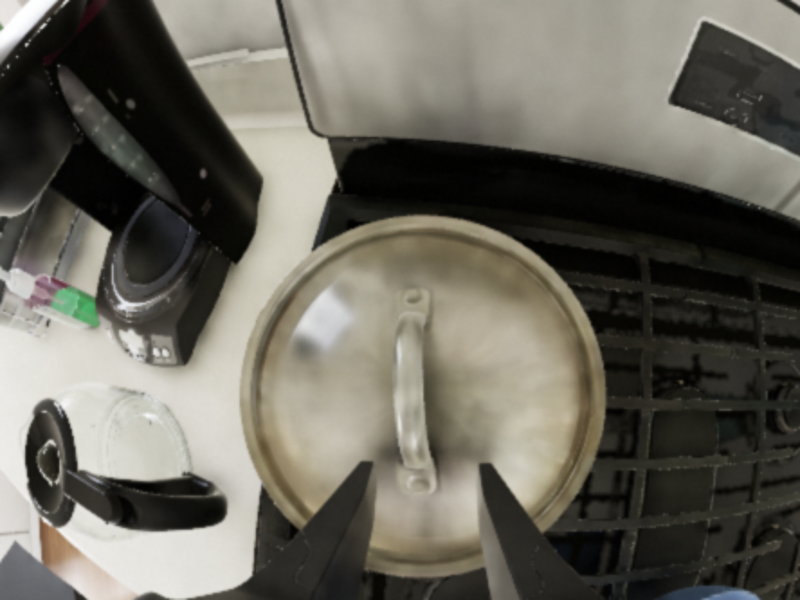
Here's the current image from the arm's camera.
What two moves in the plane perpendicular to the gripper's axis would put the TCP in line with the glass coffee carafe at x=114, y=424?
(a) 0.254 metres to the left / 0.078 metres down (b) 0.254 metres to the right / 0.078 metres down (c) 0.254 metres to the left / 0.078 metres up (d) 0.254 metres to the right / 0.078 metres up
a
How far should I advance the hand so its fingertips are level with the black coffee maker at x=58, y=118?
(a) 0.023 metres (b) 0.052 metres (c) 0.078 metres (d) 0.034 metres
c
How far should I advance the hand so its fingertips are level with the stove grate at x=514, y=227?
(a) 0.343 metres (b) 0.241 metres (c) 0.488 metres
b
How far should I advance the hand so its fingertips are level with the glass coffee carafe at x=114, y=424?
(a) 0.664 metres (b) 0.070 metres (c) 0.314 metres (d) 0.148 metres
b
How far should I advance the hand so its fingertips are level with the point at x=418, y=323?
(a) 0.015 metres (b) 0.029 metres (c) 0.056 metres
c
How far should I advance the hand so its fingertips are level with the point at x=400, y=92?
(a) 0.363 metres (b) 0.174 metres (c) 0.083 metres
b
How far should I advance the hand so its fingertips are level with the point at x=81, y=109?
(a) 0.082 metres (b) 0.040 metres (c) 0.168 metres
a
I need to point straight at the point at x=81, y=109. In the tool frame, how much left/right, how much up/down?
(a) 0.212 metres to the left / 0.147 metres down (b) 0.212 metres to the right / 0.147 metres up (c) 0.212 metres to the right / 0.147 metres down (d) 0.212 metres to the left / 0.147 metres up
d
